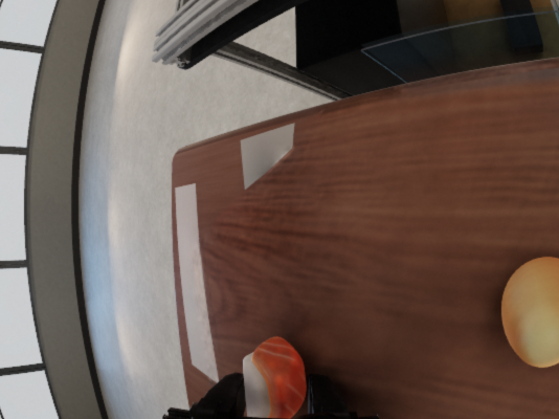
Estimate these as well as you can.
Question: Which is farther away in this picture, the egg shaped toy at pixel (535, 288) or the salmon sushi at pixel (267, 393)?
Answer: It would be the salmon sushi.

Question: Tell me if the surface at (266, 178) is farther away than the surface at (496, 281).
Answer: yes

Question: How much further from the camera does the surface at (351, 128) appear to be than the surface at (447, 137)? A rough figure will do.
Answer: About 3 cm further away.

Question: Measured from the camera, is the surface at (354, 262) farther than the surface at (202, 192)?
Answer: no

